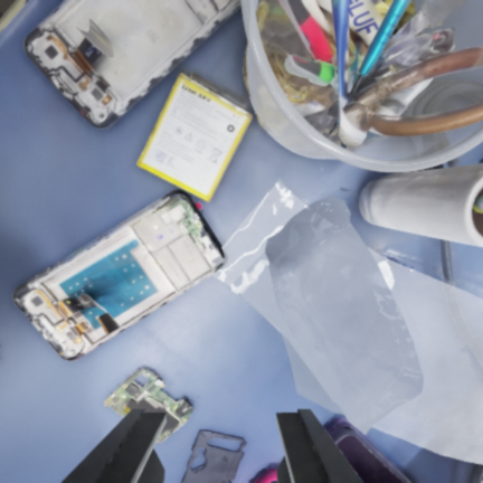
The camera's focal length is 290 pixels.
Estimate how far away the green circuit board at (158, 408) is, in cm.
25.8
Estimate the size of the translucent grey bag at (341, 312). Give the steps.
Real size ≈ 17.9 cm
Opposite edges: (292, 216), (392, 410)
Size in pixels = sqrt((392 - 292)^2 + (410 - 216)^2) = 218 px
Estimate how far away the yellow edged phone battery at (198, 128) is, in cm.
21.1
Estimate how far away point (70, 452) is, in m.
0.24
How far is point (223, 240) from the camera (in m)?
0.23
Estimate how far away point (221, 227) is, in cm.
23.1
